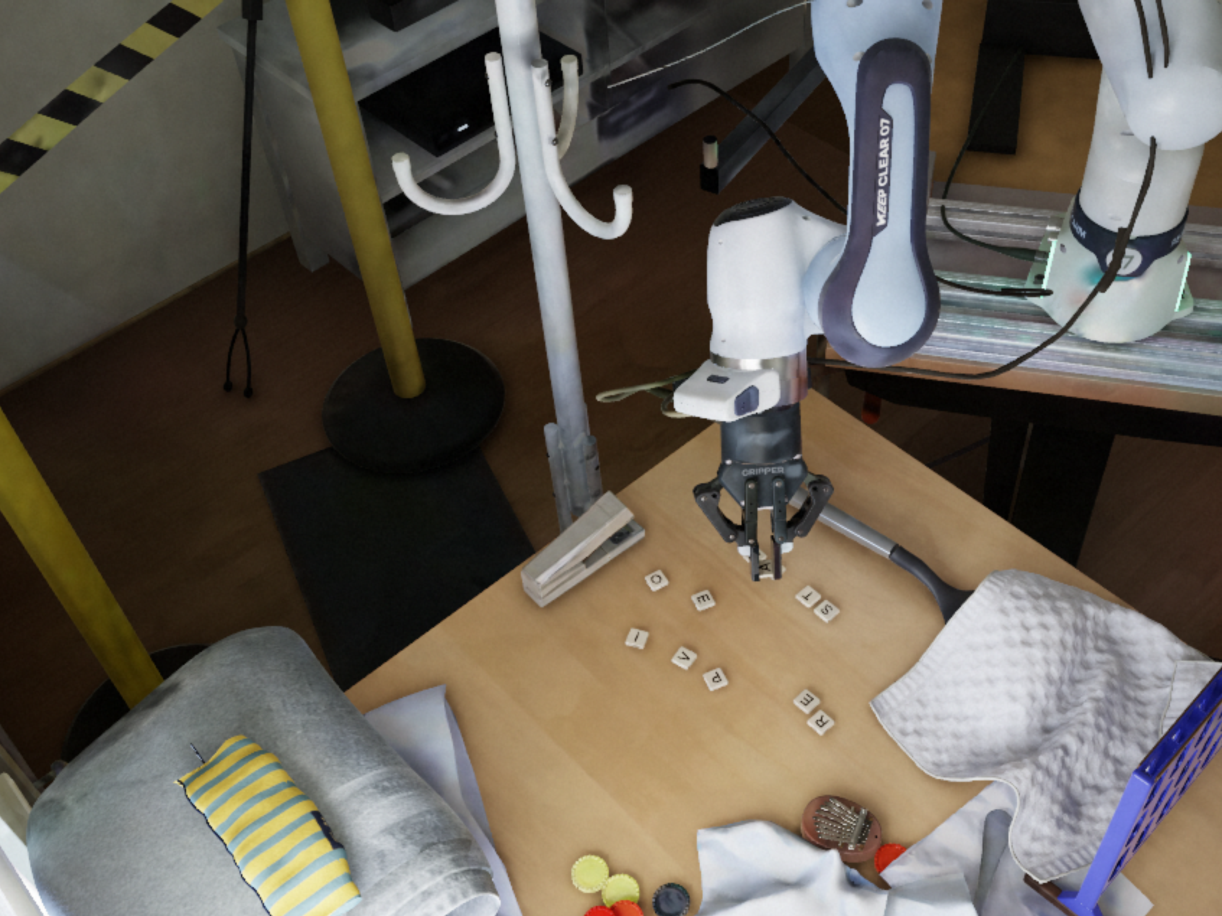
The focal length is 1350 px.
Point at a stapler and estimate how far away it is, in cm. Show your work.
Position in the image: (554, 574)
Opposite edges: (531, 598), (630, 510)
Span in pixels = √((630 − 531)² + (598 − 510)²) = 132 px
True span ≈ 13.3 cm
Distance from the camera = focal length × true span ÷ span in pixels = 1350 × 13.3 ÷ 132 = 136.0 cm
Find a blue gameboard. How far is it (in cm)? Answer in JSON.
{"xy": [1198, 746], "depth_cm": 102.4}
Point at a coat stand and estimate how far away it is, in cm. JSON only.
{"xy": [567, 456], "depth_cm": 183.3}
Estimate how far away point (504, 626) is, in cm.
134.6
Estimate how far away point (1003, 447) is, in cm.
210.0
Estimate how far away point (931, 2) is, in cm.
110.1
